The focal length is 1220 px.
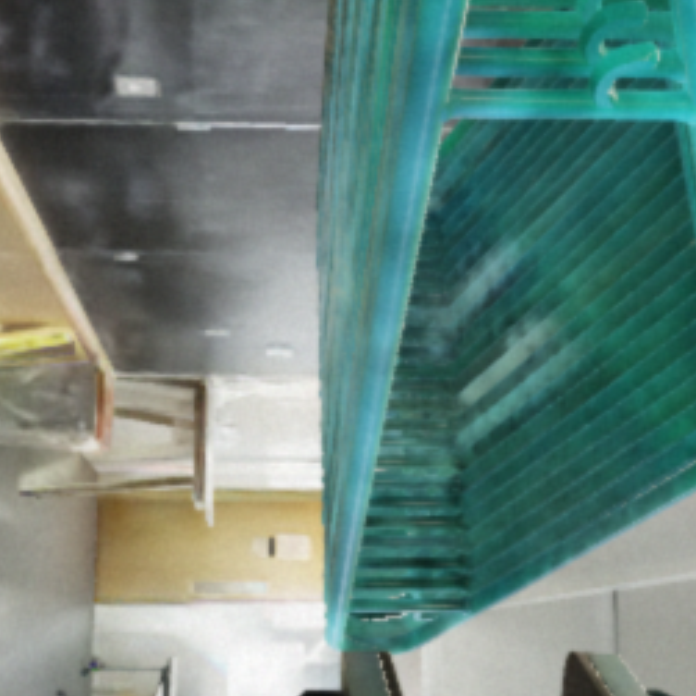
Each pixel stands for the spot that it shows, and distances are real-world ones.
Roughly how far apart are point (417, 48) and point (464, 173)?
0.36 metres

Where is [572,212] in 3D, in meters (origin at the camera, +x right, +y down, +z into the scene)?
(0.088, -0.053, 0.487)

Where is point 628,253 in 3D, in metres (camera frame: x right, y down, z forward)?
(0.100, -0.033, 0.447)

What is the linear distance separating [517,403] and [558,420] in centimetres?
3.1

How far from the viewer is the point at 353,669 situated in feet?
0.49

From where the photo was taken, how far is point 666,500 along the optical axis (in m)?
0.40

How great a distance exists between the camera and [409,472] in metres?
0.53

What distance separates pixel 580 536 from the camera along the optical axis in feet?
1.43

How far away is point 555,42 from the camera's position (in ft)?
1.75

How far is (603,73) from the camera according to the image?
23.3 centimetres

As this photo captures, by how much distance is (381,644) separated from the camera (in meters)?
0.54

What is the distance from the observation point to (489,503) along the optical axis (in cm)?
49.6

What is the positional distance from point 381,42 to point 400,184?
0.05 meters

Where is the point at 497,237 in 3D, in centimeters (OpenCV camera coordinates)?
(6.5, -4.8, 54.2)

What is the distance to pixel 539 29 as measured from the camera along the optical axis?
0.25 metres
